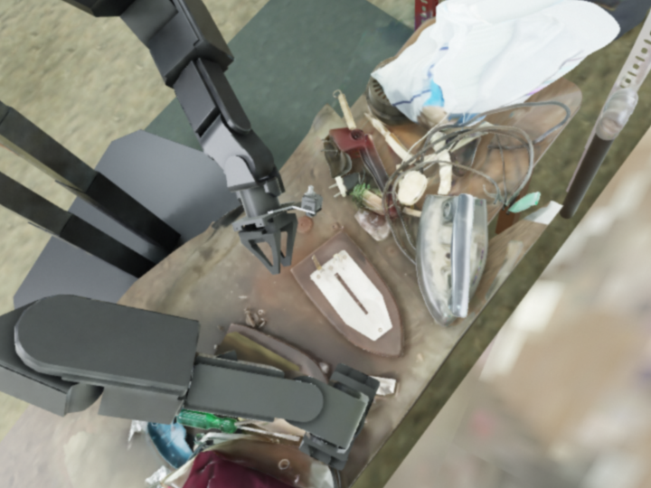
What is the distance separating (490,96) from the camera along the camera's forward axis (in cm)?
97.3

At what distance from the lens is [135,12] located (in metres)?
0.922

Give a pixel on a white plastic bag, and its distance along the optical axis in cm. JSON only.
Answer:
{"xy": [514, 61], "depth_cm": 92.9}

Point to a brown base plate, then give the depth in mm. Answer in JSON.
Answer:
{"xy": [302, 361], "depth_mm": 944}

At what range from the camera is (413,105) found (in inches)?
39.00

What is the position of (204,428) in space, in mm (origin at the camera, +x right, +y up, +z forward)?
(-198, -305, 926)

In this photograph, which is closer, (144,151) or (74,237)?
(74,237)

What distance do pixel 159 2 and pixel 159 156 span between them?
651 mm

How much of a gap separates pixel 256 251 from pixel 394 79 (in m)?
0.410

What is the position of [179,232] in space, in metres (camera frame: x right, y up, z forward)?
(-0.369, 0.029, 1.423)

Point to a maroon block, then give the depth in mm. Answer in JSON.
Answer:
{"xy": [345, 148], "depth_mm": 1011}

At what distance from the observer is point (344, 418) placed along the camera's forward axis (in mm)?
649

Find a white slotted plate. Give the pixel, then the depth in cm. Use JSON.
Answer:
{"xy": [376, 315], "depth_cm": 94.0}

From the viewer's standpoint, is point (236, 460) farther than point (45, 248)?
No

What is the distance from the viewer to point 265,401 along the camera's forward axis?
0.614 m

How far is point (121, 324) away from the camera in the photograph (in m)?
0.568

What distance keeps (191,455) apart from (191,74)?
62.3 cm

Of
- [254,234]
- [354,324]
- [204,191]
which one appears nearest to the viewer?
[254,234]

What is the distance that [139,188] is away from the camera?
4.904 ft

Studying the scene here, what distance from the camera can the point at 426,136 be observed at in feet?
3.287

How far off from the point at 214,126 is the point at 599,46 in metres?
0.612
